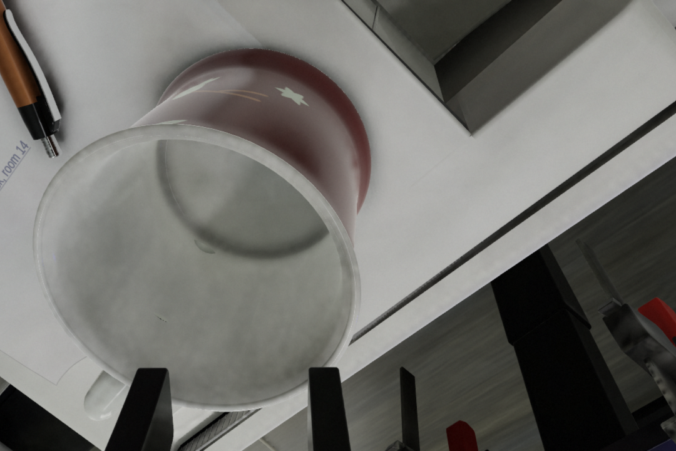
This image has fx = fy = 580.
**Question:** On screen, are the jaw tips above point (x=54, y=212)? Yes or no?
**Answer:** no

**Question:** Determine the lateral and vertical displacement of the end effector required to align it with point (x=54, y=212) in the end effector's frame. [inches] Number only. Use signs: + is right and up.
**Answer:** -2.0, +1.5

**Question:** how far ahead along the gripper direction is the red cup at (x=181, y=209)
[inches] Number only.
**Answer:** 4.5

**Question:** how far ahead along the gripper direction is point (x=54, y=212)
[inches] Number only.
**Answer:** 1.2

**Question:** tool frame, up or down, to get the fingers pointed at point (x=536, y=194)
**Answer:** up

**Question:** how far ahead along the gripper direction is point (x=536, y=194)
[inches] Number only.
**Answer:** 3.9

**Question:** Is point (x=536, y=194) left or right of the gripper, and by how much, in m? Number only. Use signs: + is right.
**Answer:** +0.110

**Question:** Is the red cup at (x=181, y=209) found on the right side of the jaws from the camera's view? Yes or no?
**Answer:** no

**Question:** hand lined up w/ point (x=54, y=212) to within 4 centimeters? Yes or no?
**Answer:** no

